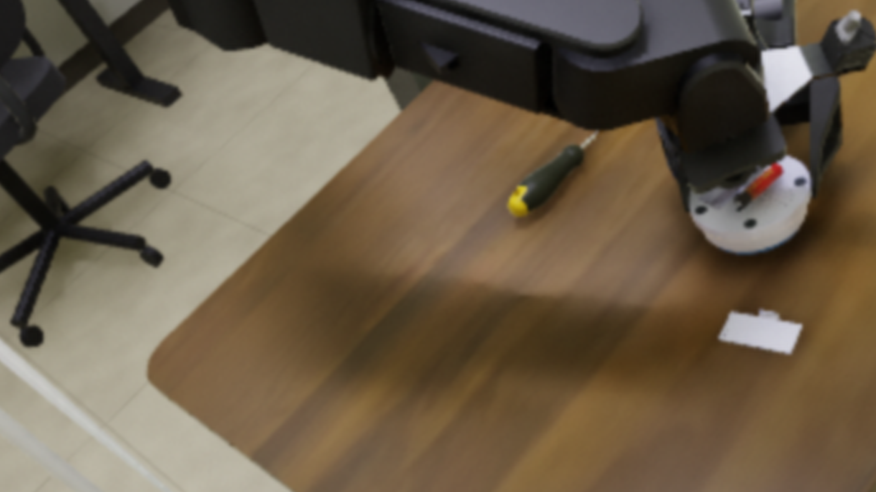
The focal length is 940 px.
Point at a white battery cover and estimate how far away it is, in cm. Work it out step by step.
Pixel: (747, 327)
Edge pixels: (726, 322), (796, 336)
Span in pixels = sqrt((796 - 726)^2 + (336 - 322)^2) = 71 px
True span: about 5.1 cm
Depth = focal length * true span / span in pixels = 940 * 5.1 / 71 = 67.5 cm
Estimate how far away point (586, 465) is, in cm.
65.4
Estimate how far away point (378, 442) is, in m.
0.74
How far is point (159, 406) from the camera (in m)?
2.09
